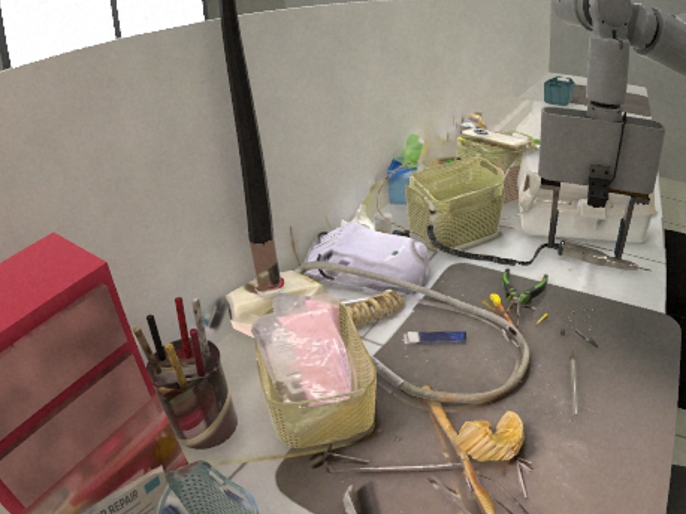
The red drawers at column 23, row 402 are at a depth of 237 mm.
When pixel column 30, row 443 and the gray work mat at column 601, row 508 are compared by distance to the camera, the closer is pixel column 30, row 443.
In the real scene, the gray work mat at column 601, row 508 and the red drawers at column 23, row 402 are separated by 483 mm, point to point.
From the viewpoint of this photo, pixel column 108, row 319 is 288 mm away.
The distance from the camera to pixel column 604, row 404 comes out to 484 mm.
The distance of pixel column 389, row 437 from pixel column 108, row 319 is about 316 mm.
Relative to the camera, pixel column 389, row 437 sits at a depth of 482 mm.
The camera is separated from pixel column 601, row 42 by 464 mm.
